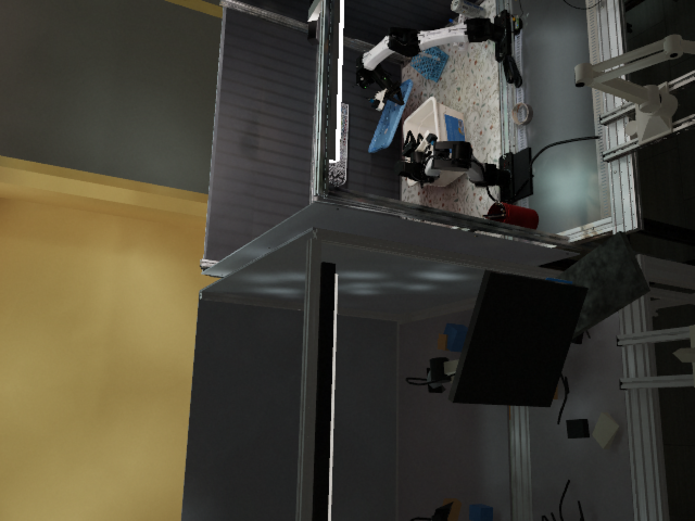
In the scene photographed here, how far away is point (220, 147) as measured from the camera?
9.249 ft

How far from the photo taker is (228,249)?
2.76m

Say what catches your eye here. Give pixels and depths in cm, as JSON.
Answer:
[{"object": "blue plastic bin lid", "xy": [389, 111], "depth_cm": 310.4}, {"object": "blue test tube rack", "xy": [433, 64], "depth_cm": 298.1}]

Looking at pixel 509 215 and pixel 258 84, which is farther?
pixel 258 84

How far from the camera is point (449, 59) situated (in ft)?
9.79

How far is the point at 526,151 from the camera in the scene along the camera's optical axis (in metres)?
2.43

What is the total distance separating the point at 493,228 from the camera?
2.05 metres

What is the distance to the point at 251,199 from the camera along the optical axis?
284.6cm

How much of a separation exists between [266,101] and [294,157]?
0.28 meters

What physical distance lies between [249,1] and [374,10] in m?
0.56

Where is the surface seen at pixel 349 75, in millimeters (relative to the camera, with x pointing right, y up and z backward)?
(8, 903, -3236)

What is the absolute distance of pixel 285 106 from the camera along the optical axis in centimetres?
301.7

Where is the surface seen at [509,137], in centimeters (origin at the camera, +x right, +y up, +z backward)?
(62.4, 47.4, -255.2)

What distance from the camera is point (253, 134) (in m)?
2.91

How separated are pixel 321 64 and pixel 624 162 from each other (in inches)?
38.49

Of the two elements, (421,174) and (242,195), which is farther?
(242,195)

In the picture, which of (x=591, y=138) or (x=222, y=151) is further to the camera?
(x=222, y=151)

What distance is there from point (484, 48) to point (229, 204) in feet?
4.09
